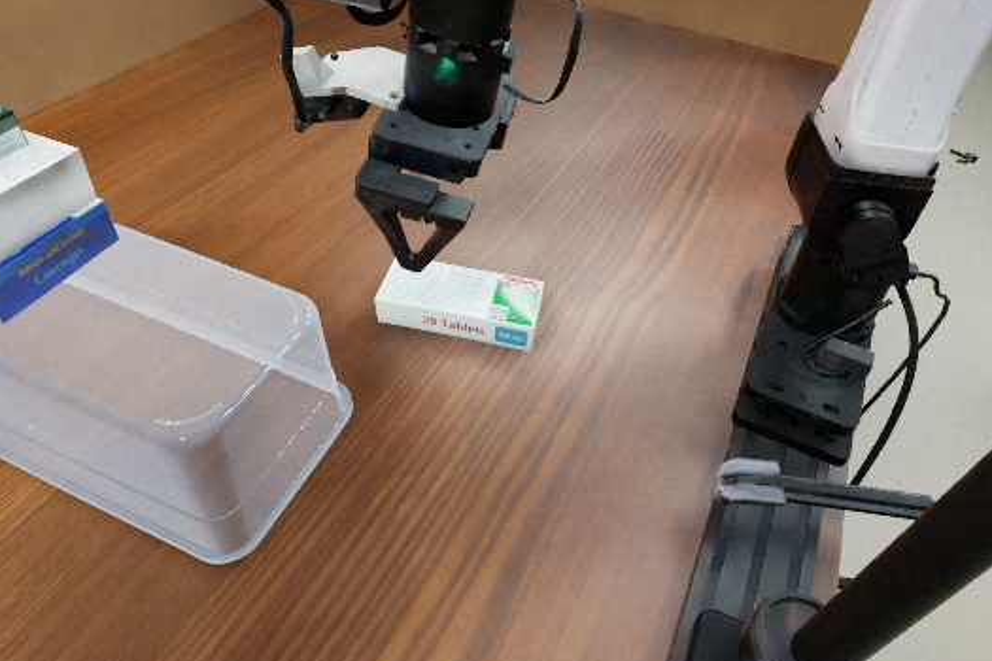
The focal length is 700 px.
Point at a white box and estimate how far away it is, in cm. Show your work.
Pixel: (475, 316)
Endpoints: (382, 286), (538, 316)
Size in pixels = √((538 - 382)² + (316 - 286)²) = 159 px
Physical size ≈ 12.0 cm
Depth = focal length × physical size / size in pixels = 700 × 12.0 / 159 = 52.8 cm
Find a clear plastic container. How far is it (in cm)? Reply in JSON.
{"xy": [123, 406], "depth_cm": 34.6}
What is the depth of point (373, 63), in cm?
43.3
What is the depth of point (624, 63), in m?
0.902
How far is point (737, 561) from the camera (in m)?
0.398
